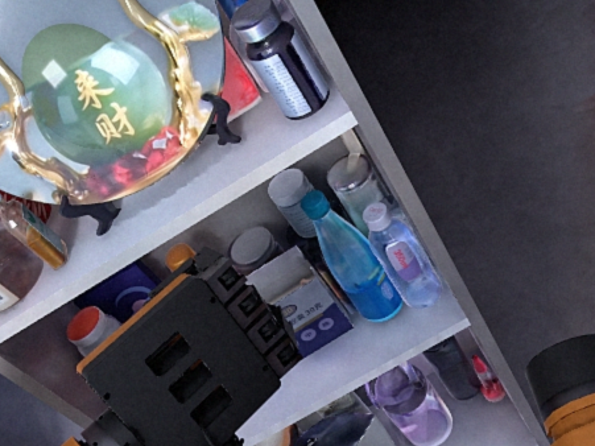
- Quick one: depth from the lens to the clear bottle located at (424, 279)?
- 0.922 m
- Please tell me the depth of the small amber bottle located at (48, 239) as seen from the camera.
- 0.734 m
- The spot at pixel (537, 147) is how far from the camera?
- 2.240 m
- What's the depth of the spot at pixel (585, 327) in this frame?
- 1.789 m
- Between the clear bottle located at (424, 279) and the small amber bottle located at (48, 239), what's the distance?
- 0.457 m
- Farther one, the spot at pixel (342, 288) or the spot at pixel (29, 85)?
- The spot at pixel (342, 288)
